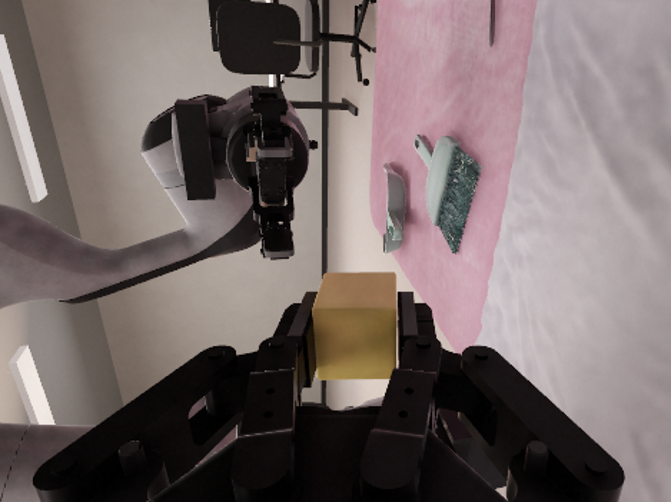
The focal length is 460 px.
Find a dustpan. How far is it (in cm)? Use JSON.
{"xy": [395, 226], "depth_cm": 67.7}
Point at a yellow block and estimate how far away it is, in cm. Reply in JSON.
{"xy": [356, 335], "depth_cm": 17.0}
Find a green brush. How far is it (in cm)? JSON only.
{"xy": [458, 166], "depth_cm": 54.4}
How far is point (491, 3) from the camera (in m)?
0.446
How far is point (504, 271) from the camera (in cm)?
44.9
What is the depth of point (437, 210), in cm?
59.5
